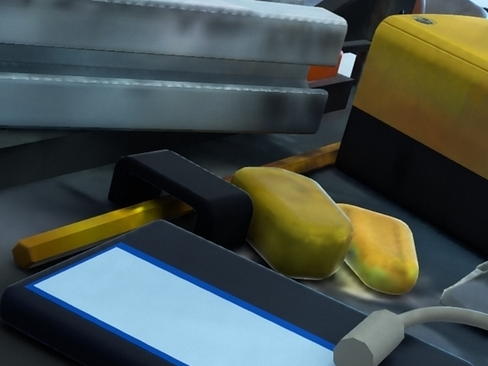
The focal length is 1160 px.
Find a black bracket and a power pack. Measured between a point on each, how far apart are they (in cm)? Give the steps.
Black bracket: pixel (215, 211), depth ≈ 30.0 cm
Power pack: pixel (205, 348), depth ≈ 24.1 cm
Offset in the image plane ≈ 3.0 cm
Depth offset = 30.0 - 24.1 = 5.9 cm
Straight-line distance = √(offset in the image plane² + depth offset²) = √(3.0² + 5.9²) = 6.6 cm
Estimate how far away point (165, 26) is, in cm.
32.9
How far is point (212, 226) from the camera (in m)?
0.30
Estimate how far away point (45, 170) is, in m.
0.32
